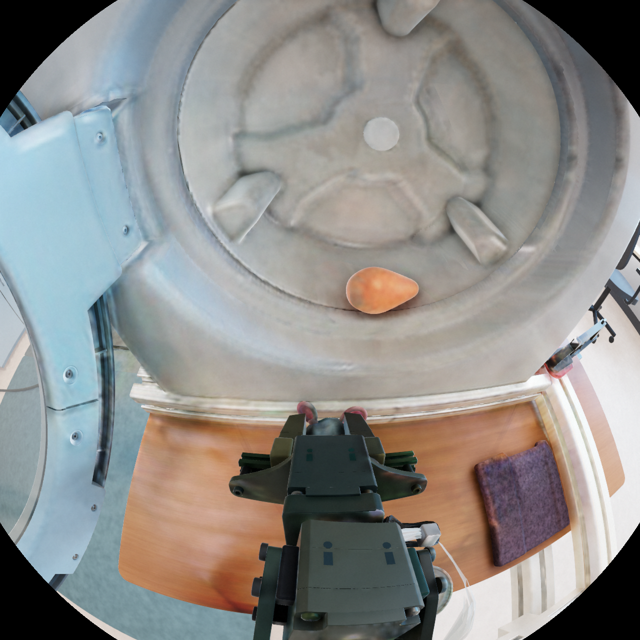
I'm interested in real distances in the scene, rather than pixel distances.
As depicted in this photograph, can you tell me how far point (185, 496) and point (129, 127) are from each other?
26.0 cm

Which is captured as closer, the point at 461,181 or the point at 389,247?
the point at 461,181

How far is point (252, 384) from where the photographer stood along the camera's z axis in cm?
18.0

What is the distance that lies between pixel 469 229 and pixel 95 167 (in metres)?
0.221

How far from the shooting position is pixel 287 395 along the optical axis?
0.193m

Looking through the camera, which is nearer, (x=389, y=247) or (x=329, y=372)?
(x=329, y=372)

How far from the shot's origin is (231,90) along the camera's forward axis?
4.58 inches

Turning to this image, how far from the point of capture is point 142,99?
6.6cm

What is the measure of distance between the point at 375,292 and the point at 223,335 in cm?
9.5

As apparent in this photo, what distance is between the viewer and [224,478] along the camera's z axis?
185 mm

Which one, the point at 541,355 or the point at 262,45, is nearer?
the point at 262,45

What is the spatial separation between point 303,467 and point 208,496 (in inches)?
6.40

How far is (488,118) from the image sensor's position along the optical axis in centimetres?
13.3

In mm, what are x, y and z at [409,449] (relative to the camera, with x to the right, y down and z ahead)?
(81, 117, 207)

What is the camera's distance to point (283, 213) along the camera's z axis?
194 millimetres

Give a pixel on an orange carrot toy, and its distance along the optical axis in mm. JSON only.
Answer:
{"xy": [370, 284], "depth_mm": 159}

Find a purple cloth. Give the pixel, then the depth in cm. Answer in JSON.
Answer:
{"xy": [530, 480], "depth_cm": 16.1}

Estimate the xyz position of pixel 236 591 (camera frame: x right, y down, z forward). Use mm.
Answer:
(-65, 210, 116)

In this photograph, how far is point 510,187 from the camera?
0.480 ft
